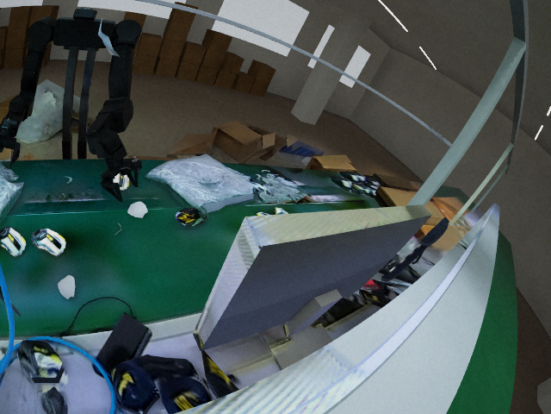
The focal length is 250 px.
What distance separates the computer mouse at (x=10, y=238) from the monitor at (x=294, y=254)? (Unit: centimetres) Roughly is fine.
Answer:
75 centimetres
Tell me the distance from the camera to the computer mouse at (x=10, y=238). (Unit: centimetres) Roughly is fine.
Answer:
41 centimetres
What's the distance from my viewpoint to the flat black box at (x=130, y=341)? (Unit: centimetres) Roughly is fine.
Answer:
45 centimetres
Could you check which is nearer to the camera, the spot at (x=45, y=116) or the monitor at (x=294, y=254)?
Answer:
the monitor at (x=294, y=254)
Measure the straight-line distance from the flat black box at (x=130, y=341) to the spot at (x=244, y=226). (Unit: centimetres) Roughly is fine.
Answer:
44 centimetres
